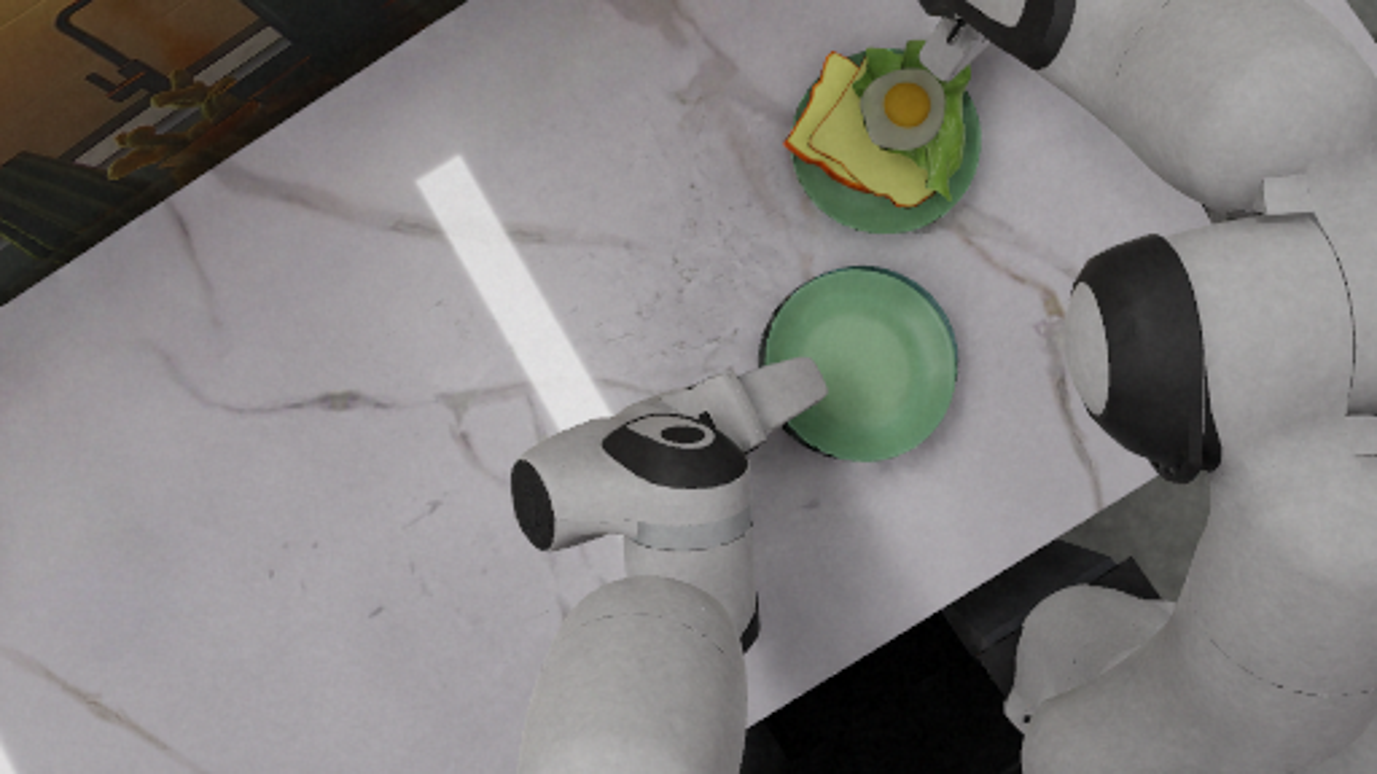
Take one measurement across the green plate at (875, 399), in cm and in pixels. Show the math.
Physical span ≈ 17.8 cm
Edges: (831, 274), (897, 456)
Span in pixels = √((897 − 831)² + (456 − 274)²) = 194 px
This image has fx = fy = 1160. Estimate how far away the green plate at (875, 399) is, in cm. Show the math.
Depth = focal length × physical span ÷ span in pixels = 1160 × 17.8 ÷ 194 = 106.4 cm
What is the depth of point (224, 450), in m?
1.159
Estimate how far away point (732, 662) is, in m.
0.586
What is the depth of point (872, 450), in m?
1.050
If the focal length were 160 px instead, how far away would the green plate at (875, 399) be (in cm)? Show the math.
Depth = focal length × physical span ÷ span in pixels = 160 × 17.8 ÷ 194 = 14.7 cm
